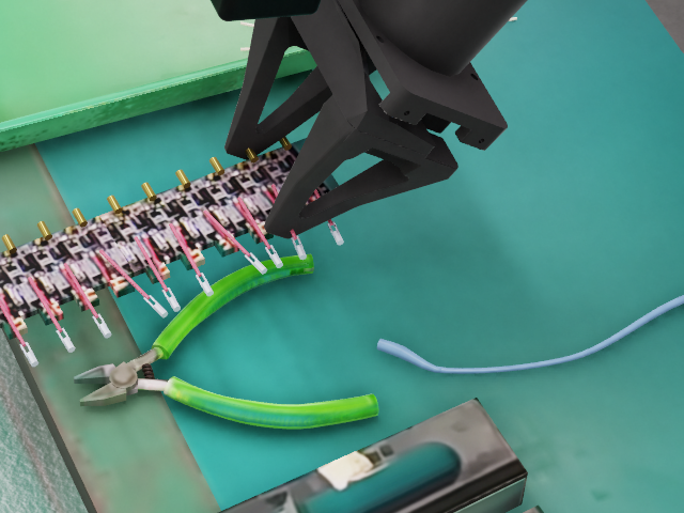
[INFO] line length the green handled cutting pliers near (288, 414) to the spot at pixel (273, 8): 17.6 cm
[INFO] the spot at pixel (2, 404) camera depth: 110.1 cm
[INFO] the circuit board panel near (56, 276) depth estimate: 107.7 cm
